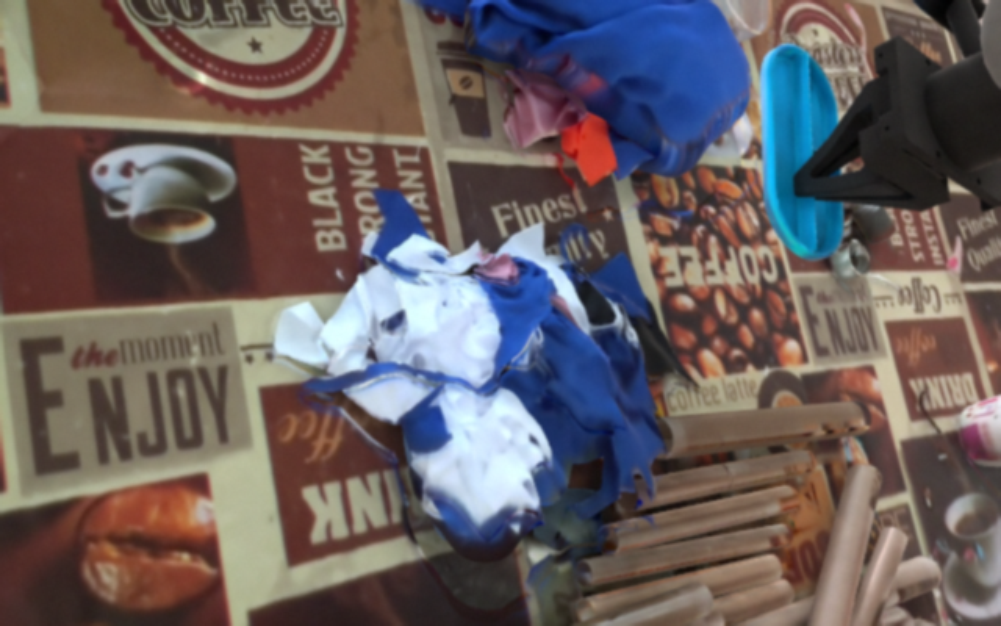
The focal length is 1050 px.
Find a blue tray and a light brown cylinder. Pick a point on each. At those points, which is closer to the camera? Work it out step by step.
Blue tray: pixel (789, 121), depth ≈ 65.2 cm
Light brown cylinder: pixel (842, 562), depth ≈ 76.1 cm
Depths: 65.2 < 76.1
Closer: blue tray
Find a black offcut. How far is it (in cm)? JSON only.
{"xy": [656, 362], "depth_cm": 73.2}
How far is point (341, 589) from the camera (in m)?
0.554
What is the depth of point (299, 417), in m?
0.564
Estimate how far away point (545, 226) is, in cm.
71.8
